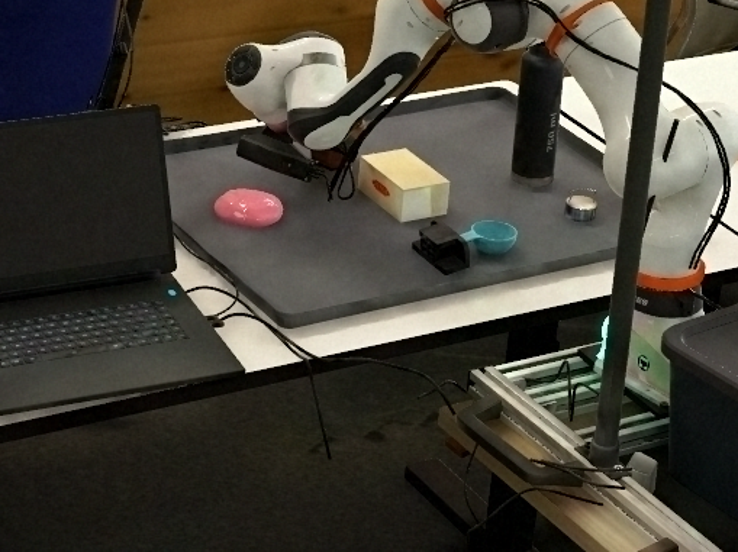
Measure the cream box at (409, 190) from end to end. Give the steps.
Real size ≈ 16.0 cm
Opposite edges: (364, 155), (440, 214)
Size in pixels = √((440 - 364)² + (214 - 155)²) = 96 px
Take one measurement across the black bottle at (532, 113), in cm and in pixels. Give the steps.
Real size ≈ 7.1 cm
Opposite edges: (516, 112), (559, 116)
Size in pixels = √((559 - 516)² + (116 - 112)²) = 43 px
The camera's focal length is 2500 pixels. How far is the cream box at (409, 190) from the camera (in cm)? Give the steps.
Depth = focal length · real size / size in pixels = 2500 · 16.0 / 96 = 416.7 cm
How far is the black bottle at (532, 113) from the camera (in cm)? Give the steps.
Depth = focal length · real size / size in pixels = 2500 · 7.1 / 43 = 412.8 cm
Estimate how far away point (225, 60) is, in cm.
591.3
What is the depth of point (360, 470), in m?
4.715
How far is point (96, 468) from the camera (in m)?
4.628
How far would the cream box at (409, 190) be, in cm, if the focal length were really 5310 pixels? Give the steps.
Depth = focal length · real size / size in pixels = 5310 · 16.0 / 96 = 885.0 cm
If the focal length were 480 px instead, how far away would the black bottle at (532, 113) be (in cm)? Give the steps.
Depth = focal length · real size / size in pixels = 480 · 7.1 / 43 = 79.3 cm
